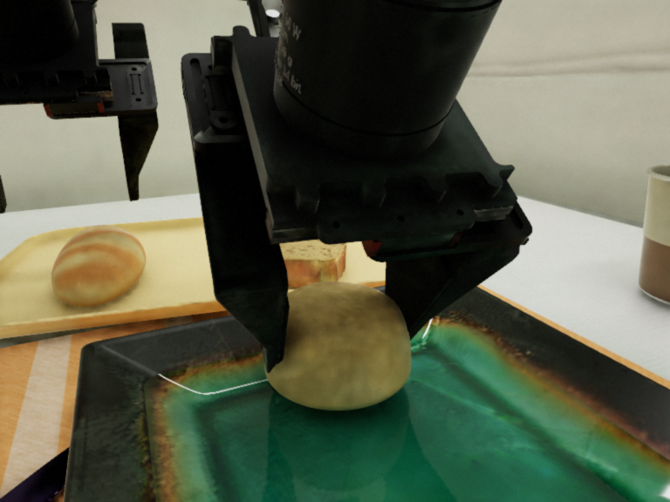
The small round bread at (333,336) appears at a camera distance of 18.5 cm.
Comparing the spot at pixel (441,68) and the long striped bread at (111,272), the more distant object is the long striped bread at (111,272).
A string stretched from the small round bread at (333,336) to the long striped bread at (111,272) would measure 20.1 cm.
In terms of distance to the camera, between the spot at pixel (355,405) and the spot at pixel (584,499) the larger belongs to the spot at pixel (355,405).
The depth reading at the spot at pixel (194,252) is 41.9 cm.
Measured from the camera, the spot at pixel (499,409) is 20.2 cm away.
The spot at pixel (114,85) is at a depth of 30.3 cm.
